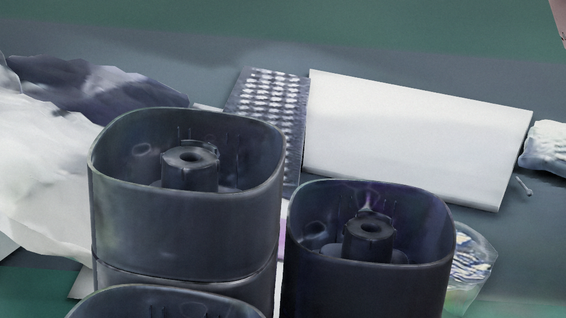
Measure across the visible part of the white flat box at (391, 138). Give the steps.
Physical span ≈ 19.6 cm
Edges: (305, 122), (515, 162)
Span in the image = √((515 − 305)² + (162 − 122)²) = 214 px
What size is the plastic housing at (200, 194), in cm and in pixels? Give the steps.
Physical span ≈ 8.0 cm
Edges: (88, 185), (281, 202)
Span in the image = √((281 − 88)² + (202 − 185)²) = 194 px
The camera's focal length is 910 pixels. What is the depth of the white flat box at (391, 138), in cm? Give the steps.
Depth = focal length × physical span / span in the image = 910 × 19.6 / 214 = 83.3 cm
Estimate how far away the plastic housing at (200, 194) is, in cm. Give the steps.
Depth = focal length × physical span / span in the image = 910 × 8.0 / 194 = 37.5 cm
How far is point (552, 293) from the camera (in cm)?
64.7
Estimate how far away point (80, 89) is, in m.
0.79
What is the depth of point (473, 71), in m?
1.03
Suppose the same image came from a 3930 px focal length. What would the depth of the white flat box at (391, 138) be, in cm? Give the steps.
Depth = focal length × physical span / span in the image = 3930 × 19.6 / 214 = 359.9 cm
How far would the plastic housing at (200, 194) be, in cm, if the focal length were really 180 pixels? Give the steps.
Depth = focal length × physical span / span in the image = 180 × 8.0 / 194 = 7.4 cm
